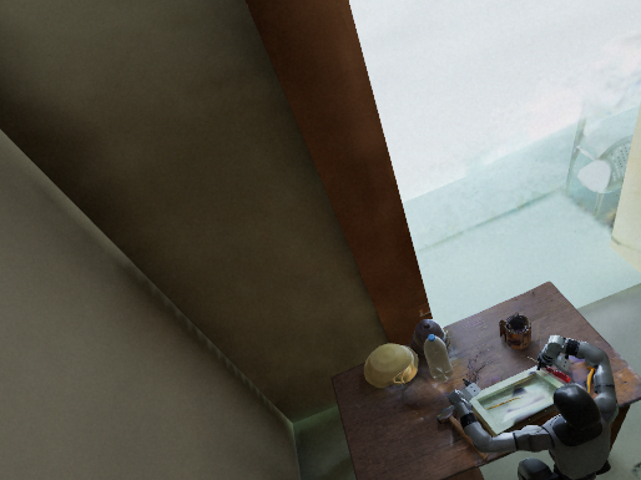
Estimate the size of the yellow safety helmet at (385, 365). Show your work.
Actual span ~ 26.7 cm
Edge pixels: (364, 365), (417, 365)
Span in pixels = 417 - 364 = 53 px
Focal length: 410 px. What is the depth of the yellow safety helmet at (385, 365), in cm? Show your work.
Depth = focal length * actual span / span in pixels = 410 * 26.7 / 53 = 206.5 cm
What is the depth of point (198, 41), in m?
1.281
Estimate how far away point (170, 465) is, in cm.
145.3
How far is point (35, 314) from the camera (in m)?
1.148
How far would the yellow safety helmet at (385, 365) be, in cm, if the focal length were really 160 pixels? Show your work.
Depth = focal length * actual span / span in pixels = 160 * 26.7 / 53 = 80.6 cm
